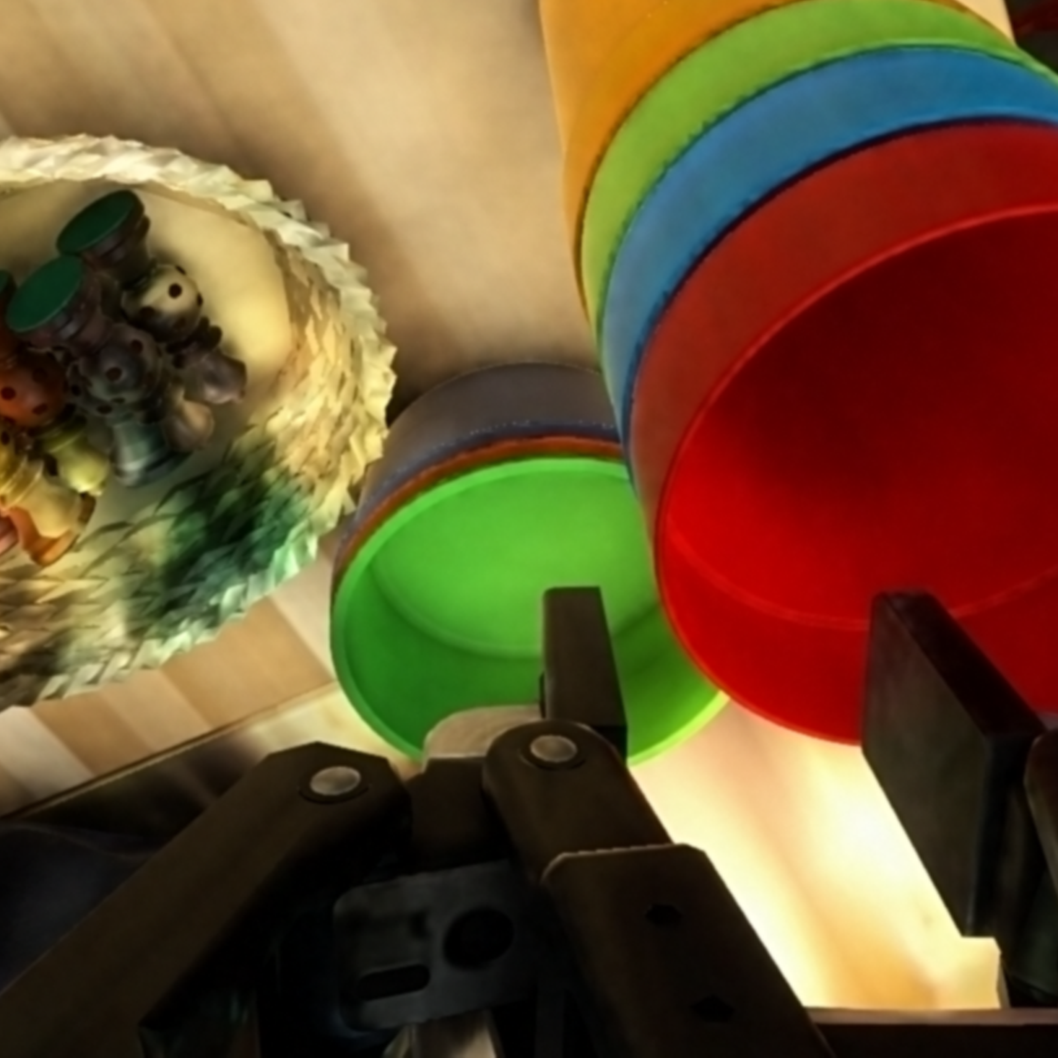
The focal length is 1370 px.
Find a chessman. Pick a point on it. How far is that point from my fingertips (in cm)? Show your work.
Where the fingertips would meet: pixel (729, 659), depth ≈ 16.4 cm
Chessman: pixel (192, 346), depth ≈ 39.7 cm
Forward = object depth - fingertip depth = 39.7 - 16.4 = 23.3 cm
Right of the fingertips ≈ -11.1 cm
Down from the fingertips ≈ -5.2 cm
Total distance = √(forward² + right² + down²) = √(23.3² + (-11.1)² + (-5.2)²) = 26.3 cm
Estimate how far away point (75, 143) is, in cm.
33.5
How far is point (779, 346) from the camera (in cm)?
27.8
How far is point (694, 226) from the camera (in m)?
0.185
